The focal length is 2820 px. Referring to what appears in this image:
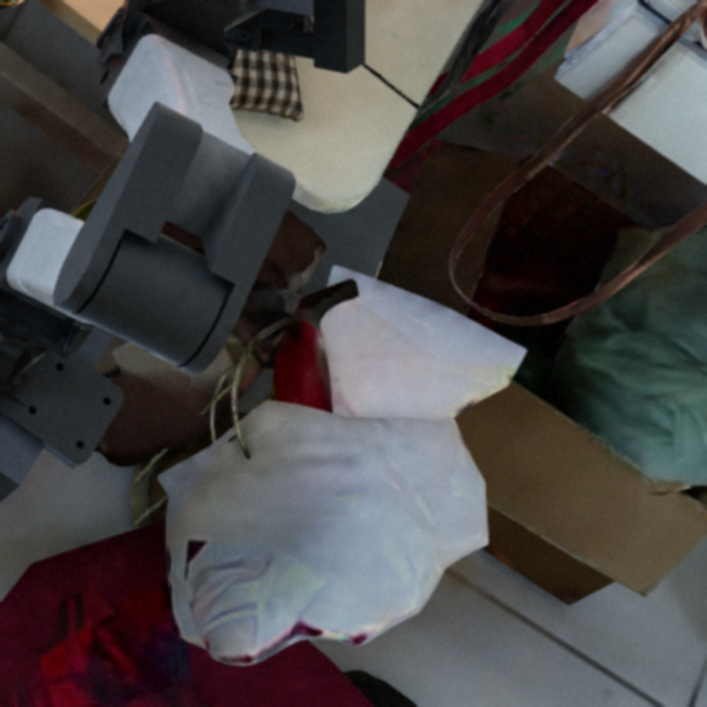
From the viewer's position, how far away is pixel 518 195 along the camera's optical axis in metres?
2.712

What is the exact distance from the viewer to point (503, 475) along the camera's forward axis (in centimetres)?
260.1

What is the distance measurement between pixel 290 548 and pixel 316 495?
2.03 inches

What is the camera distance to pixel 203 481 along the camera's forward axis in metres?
2.440

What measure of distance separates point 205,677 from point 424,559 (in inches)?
10.30

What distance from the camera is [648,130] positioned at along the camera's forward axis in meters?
2.253

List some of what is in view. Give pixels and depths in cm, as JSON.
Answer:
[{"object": "white bag", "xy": [388, 500], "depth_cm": 239.3}, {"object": "brown leather handbag", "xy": [659, 249], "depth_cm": 234.1}]

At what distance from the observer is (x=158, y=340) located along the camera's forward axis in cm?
156.0

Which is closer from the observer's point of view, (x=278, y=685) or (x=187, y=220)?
(x=187, y=220)

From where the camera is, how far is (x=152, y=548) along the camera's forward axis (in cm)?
255.7

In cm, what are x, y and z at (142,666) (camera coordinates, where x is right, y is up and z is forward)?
(-18.5, -27.5, 248.2)

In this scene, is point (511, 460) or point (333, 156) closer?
point (333, 156)

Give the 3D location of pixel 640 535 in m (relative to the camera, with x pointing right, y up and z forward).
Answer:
(0.268, -0.170, 2.635)

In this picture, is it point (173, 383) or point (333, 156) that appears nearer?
point (333, 156)

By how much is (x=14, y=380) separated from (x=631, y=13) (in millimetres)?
580

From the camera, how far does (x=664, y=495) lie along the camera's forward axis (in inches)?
103.31

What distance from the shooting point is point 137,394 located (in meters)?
2.536

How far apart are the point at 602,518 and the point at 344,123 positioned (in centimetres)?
65.2
